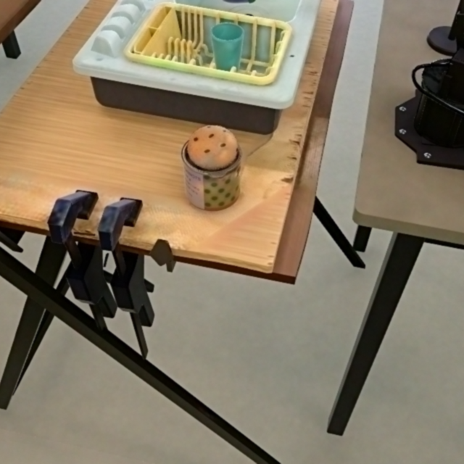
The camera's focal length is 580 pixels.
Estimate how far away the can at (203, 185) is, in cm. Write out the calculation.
Real size: about 6.1 cm
Opposite edges: (184, 186), (240, 185)
Size in the image = sqrt((240 - 184)^2 + (186 - 185)^2) = 56 px
Distance from the camera = focal length * real size / size in the image = 580 * 6.1 / 56 = 63.2 cm
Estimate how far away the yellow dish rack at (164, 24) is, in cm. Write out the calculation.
Real size: about 18.4 cm
Opposite edges: (137, 29), (284, 55)
Size in the image = sqrt((284 - 137)^2 + (55 - 29)^2) = 149 px
Distance from the camera = focal length * real size / size in the image = 580 * 18.4 / 149 = 71.6 cm
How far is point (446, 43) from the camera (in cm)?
91.4
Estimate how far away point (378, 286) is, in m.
0.825
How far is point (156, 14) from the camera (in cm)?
73.3
